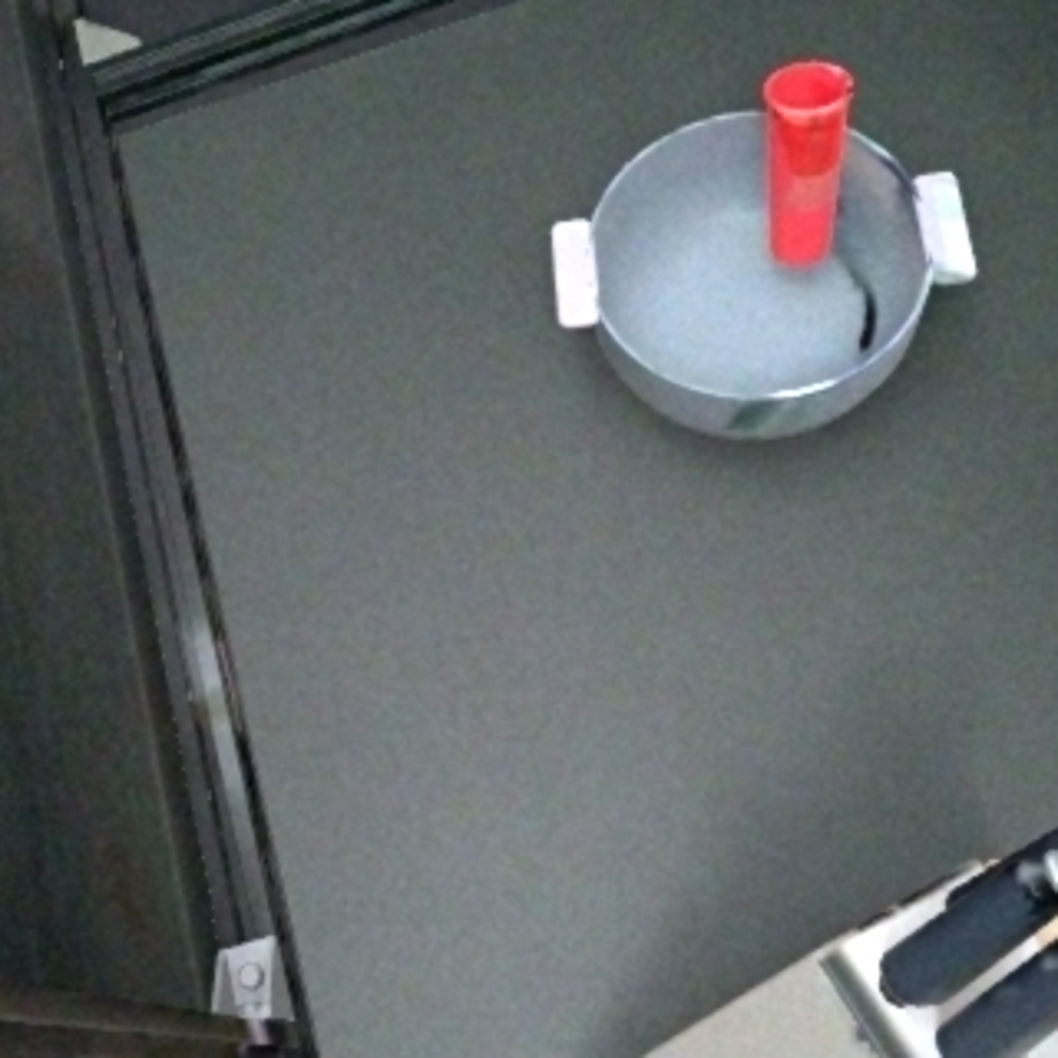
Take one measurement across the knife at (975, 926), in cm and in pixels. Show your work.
Real size ≈ 1.7 cm
Opposite edges: (956, 899), (1000, 961)
Apparent size = sqrt((1000 - 956)^2 + (961 - 899)^2) = 76 px
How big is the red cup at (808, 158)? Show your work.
Real size ≈ 7.2 cm
Opposite edges: (808, 63), (808, 263)
Apparent size = 263 - 63 = 200 px
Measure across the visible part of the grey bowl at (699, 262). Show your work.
Real size ≈ 12.3 cm
Opposite edges: (648, 145), (888, 375)
Apparent size = sqrt((888 - 648)^2 + (375 - 145)^2) = 332 px
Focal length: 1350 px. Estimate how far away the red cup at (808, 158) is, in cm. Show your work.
Depth = focal length * real size / apparent size = 1350 * 7.2 / 200 = 48.6 cm
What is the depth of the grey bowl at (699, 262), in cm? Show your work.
Depth = focal length * real size / apparent size = 1350 * 12.3 / 332 = 50.0 cm
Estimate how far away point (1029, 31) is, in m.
0.55
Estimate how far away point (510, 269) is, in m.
0.55
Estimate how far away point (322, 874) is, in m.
0.47
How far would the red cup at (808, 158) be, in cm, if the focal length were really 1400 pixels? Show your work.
Depth = focal length * real size / apparent size = 1400 * 7.2 / 200 = 50.4 cm
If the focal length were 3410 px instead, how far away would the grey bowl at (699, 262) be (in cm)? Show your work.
Depth = focal length * real size / apparent size = 3410 * 12.3 / 332 = 126.3 cm
